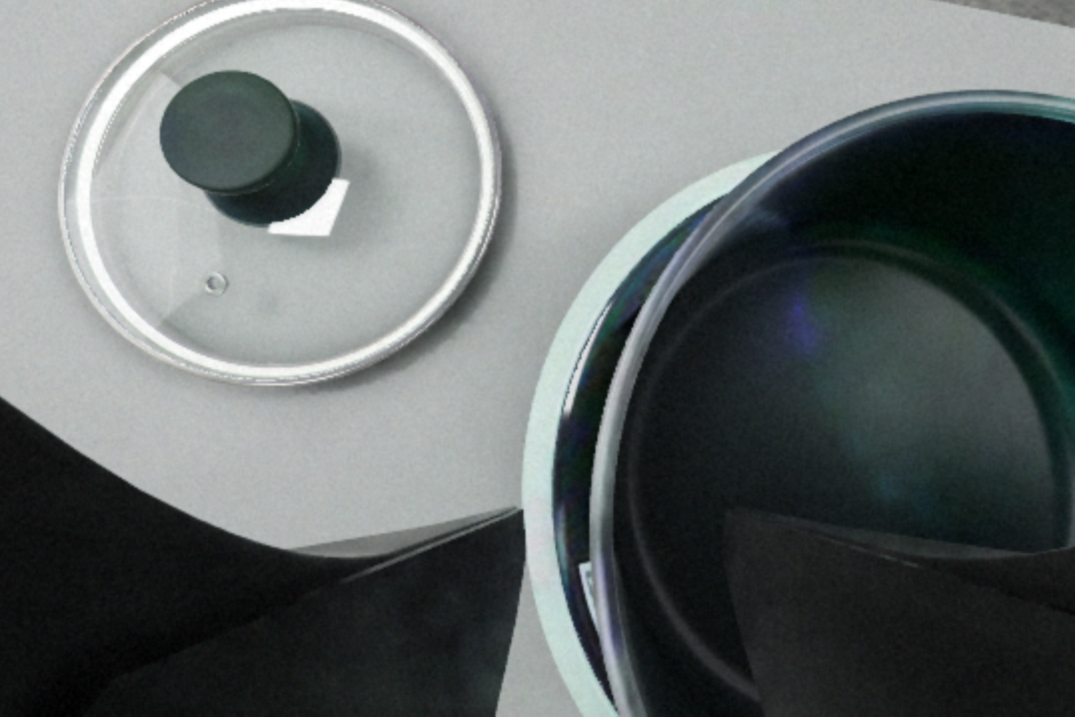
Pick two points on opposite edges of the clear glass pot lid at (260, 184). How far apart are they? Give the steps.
Physical span: about 19.8 cm
Endpoints: (57, 184), (501, 184)
Apparent span = 501 - 57 = 444 px
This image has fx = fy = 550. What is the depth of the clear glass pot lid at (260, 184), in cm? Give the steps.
Distance = focal length * physical span / apparent span = 550 * 19.8 / 444 = 24.5 cm
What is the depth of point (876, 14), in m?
0.315
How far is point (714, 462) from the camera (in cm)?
19.4
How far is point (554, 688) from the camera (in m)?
0.246
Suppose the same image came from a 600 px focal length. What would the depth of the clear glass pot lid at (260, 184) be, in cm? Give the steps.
Distance = focal length * physical span / apparent span = 600 * 19.8 / 444 = 26.8 cm
